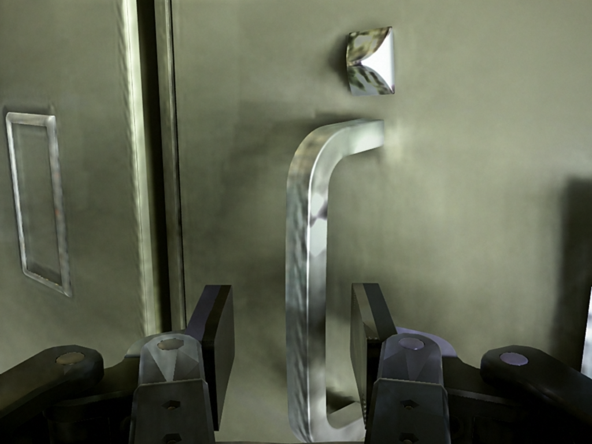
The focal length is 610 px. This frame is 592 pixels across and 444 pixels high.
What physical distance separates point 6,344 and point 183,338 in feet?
0.970

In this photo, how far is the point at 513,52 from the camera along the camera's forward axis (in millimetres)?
138

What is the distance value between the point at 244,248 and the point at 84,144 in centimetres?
9.6

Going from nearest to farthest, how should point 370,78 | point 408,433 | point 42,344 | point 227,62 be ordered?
point 408,433 → point 370,78 → point 227,62 → point 42,344

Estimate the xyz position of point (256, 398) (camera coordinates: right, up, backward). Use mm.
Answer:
(-15, -65, -225)

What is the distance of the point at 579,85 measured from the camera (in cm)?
12.9

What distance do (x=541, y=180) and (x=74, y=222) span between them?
21.2 centimetres

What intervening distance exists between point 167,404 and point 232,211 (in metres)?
0.126

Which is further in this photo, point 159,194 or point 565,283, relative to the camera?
point 159,194

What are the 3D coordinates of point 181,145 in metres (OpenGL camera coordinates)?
(-0.043, 0.029, -0.230)

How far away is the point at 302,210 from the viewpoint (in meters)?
0.150

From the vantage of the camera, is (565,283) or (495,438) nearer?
(495,438)

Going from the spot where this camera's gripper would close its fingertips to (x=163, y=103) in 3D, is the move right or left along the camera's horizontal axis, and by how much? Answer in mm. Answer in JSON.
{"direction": "left", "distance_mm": 50}

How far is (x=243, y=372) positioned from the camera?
0.747 ft

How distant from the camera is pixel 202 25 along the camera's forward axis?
0.690 feet

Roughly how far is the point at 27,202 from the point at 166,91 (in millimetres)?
128

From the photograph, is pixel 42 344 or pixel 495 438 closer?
pixel 495 438

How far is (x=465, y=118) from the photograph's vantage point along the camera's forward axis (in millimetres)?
148

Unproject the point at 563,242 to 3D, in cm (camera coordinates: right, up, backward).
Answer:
(6.0, -0.5, -13.7)

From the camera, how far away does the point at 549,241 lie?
0.457 ft

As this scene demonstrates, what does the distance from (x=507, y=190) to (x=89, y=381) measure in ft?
0.330

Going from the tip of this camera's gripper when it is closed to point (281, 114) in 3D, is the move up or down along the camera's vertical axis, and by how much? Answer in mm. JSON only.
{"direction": "up", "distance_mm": 60}

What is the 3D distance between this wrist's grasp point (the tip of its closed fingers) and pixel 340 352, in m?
0.030

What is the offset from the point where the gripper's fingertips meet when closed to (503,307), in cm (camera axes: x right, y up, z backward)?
(5.2, 0.5, 1.9)

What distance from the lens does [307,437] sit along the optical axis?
0.165m

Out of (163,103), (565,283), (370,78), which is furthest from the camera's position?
(163,103)

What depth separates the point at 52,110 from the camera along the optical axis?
0.907 feet
